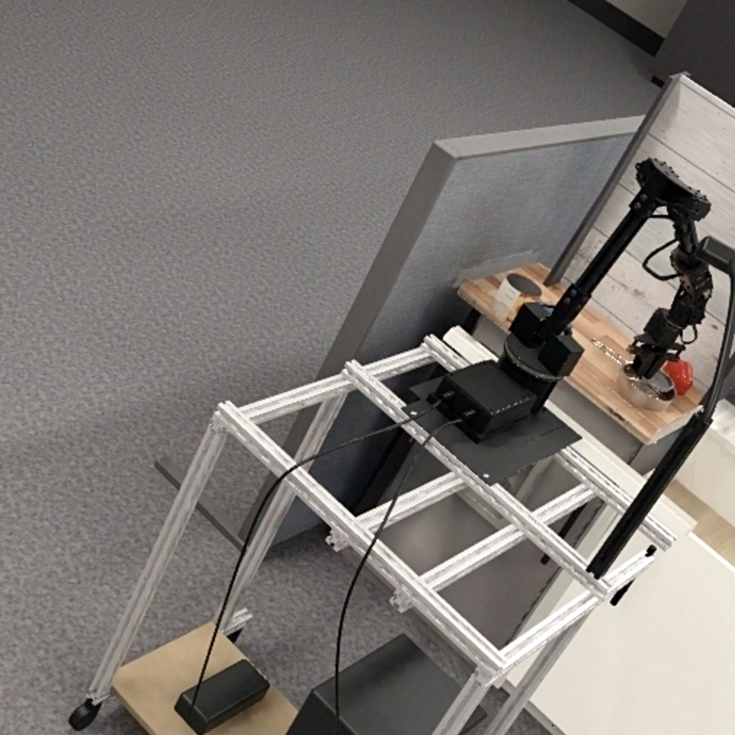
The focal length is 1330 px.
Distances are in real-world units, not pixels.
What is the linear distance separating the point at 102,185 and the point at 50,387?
853 millimetres

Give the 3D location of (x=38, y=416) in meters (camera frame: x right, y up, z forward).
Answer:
(-0.599, -0.089, 2.417)

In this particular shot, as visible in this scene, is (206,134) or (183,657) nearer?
(183,657)

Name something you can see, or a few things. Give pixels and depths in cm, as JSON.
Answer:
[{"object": "silver metal pan", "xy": [632, 394], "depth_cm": 206.3}]

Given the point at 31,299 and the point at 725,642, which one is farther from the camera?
the point at 31,299

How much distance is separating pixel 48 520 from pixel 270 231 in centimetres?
133.8

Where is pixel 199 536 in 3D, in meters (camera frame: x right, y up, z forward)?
(-0.295, -0.298, 2.337)

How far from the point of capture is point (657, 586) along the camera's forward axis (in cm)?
211.3

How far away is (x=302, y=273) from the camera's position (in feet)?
10.713

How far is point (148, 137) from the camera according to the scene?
3.516 metres

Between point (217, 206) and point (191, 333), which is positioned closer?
point (191, 333)

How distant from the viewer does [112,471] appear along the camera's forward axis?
2.380 metres

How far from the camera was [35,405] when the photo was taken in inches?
95.93

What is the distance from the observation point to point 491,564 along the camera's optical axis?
2247 millimetres

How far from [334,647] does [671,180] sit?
3.268 feet

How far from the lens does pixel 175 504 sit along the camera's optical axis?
5.546 ft

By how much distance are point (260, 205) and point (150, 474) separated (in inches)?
48.17

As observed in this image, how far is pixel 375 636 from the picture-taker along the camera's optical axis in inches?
91.29
